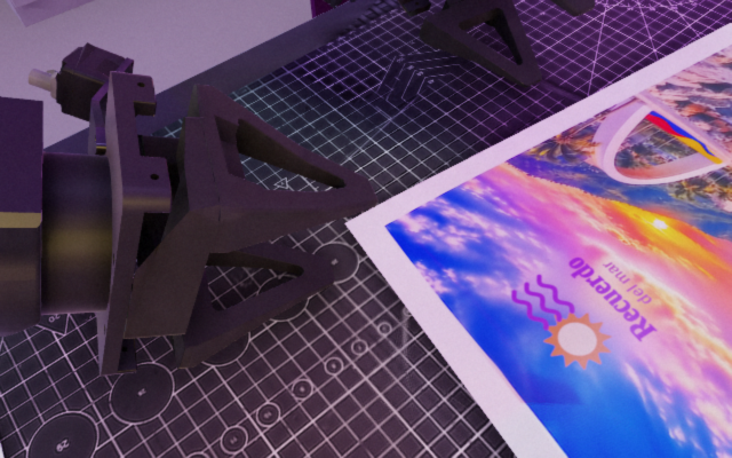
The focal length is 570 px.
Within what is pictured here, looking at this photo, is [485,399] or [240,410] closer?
[485,399]

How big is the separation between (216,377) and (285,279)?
5.8 cm

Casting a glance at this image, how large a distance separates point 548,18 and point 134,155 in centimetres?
34.4

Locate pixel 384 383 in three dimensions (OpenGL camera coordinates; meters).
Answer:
(0.008, -0.069, -0.257)

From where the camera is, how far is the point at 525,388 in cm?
22.9

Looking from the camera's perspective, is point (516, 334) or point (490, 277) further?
point (490, 277)

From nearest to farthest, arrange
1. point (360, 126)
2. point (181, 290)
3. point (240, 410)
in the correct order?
1. point (181, 290)
2. point (240, 410)
3. point (360, 126)

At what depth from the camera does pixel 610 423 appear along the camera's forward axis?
21.6 cm

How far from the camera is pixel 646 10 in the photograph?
419mm

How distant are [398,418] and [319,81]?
22.9cm

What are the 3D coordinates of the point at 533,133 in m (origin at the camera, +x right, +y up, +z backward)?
(0.094, 0.053, -0.321)

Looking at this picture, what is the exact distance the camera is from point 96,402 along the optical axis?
0.255 meters

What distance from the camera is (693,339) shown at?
23.1 cm

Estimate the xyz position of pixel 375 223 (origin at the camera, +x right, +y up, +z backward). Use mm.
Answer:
(5, 3, -296)

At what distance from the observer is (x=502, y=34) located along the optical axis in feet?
1.247

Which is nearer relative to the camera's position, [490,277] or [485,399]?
[485,399]

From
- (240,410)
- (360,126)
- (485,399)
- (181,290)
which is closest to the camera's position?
(181,290)

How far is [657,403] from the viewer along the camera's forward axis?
8.60 inches

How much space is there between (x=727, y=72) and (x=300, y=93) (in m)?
0.254

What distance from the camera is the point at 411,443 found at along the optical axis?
0.241 metres

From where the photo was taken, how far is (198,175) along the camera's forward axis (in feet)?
0.590

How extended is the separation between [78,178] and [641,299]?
22.4cm

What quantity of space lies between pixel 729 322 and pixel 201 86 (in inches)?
8.96
